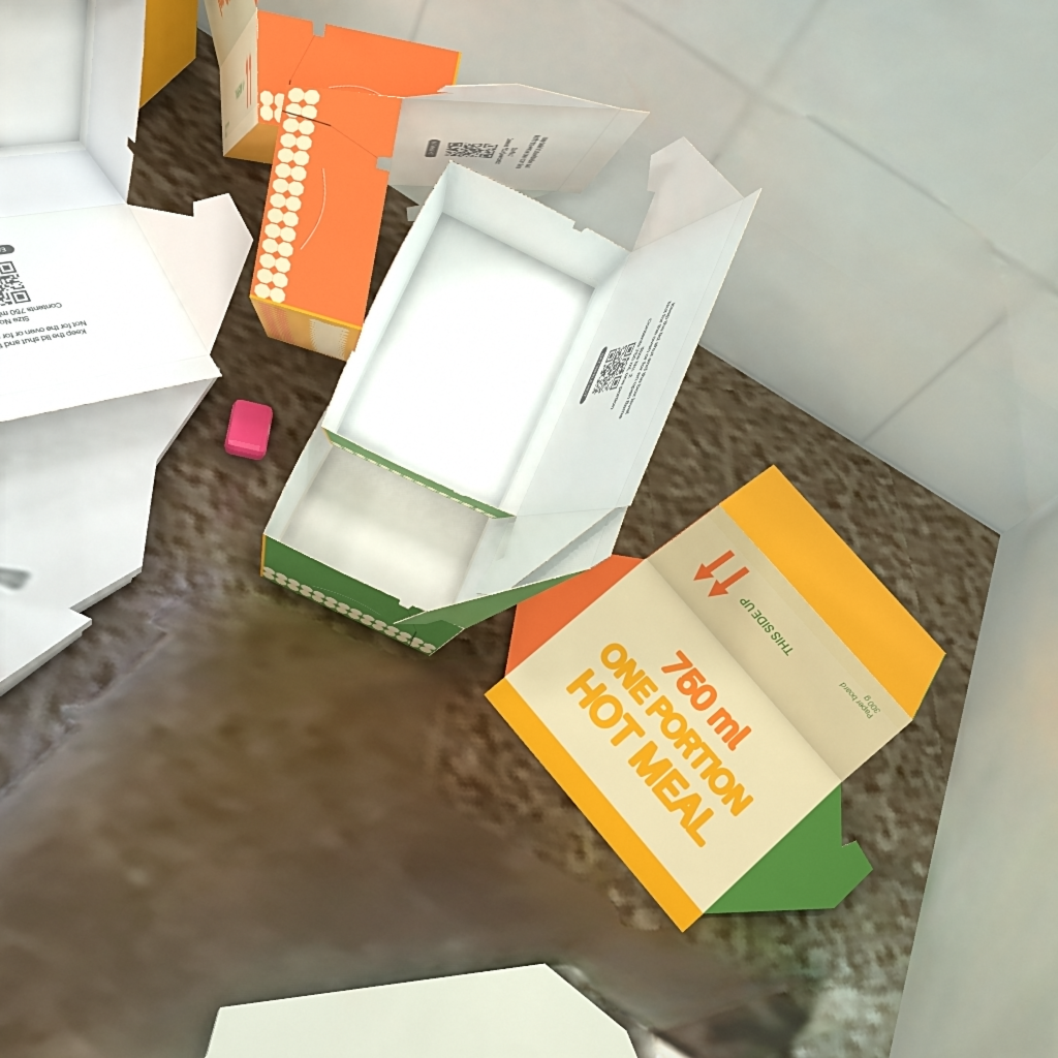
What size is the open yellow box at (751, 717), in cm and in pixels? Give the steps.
True size ≈ 21.7 cm
Endpoints: (615, 554), (862, 850)
Size in pixels = √((862 − 615)² + (850 − 554)²) = 386 px
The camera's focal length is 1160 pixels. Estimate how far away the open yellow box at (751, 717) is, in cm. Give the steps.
Depth = focal length × true size / size in pixels = 1160 × 21.7 / 386 = 65.2 cm
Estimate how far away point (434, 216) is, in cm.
67.7
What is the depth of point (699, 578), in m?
0.667
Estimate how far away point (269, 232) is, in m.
0.557
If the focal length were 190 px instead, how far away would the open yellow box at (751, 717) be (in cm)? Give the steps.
Depth = focal length × true size / size in pixels = 190 × 21.7 / 386 = 10.7 cm
